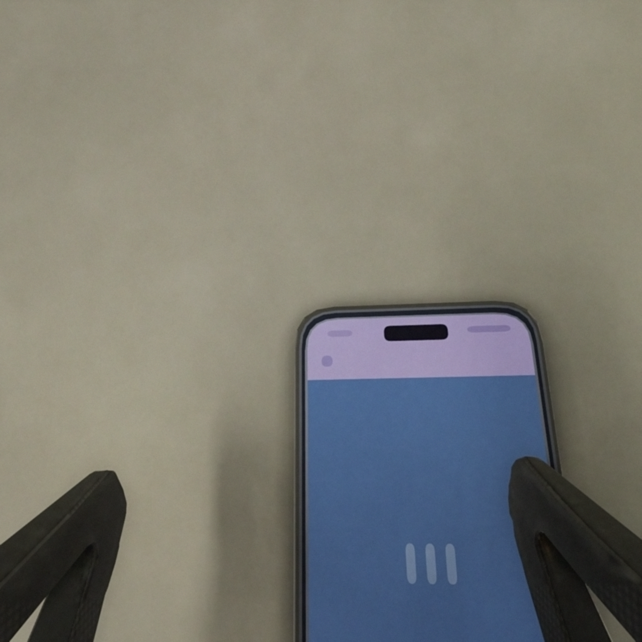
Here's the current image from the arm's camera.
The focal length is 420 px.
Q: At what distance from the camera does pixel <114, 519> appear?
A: 9.5 cm
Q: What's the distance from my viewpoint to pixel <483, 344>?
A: 12.8 cm
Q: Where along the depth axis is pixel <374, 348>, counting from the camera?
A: 13.1 cm
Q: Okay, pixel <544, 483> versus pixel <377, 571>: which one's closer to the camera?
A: Pixel <544, 483>
